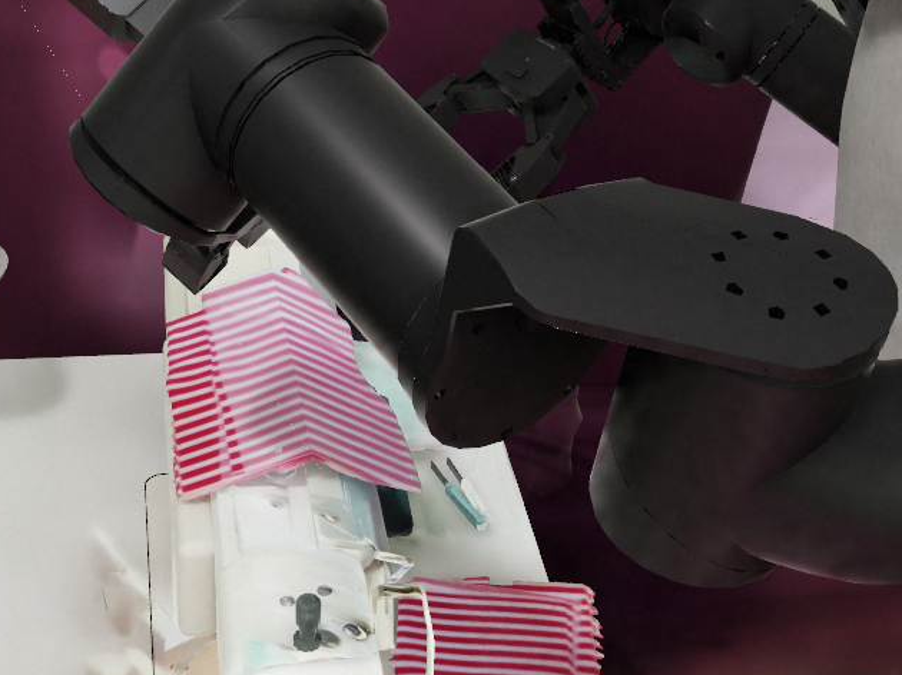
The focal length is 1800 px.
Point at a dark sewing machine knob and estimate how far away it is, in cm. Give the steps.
Position in the image: (304, 621)
Edge pixels: (307, 593), (307, 651)
Size in the image = 651 - 593 = 58 px
Actual size: about 3.4 cm
Depth = focal length * actual size / size in the image = 1800 * 3.4 / 58 = 105.5 cm
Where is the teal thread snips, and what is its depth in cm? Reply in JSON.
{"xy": [474, 509], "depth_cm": 144.6}
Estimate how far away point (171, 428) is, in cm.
118.5
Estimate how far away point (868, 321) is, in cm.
55.9
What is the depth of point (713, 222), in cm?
58.6
